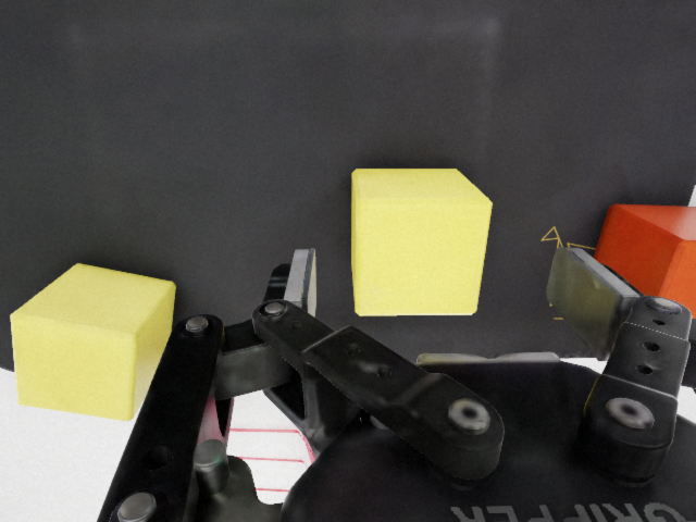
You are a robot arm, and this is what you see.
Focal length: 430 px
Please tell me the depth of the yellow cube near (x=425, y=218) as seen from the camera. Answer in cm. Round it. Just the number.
16
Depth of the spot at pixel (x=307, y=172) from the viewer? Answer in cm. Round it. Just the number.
20
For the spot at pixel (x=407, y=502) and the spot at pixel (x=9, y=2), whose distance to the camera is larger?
spot at pixel (x=9, y=2)
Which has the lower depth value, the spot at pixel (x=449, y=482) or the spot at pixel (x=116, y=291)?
spot at pixel (x=449, y=482)
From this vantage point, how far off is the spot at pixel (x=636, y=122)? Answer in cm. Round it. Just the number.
19
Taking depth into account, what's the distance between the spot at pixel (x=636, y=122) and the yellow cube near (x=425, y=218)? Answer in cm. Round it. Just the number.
12
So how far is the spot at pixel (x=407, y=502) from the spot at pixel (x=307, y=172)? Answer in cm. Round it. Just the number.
16
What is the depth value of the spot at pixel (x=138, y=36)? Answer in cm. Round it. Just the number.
17
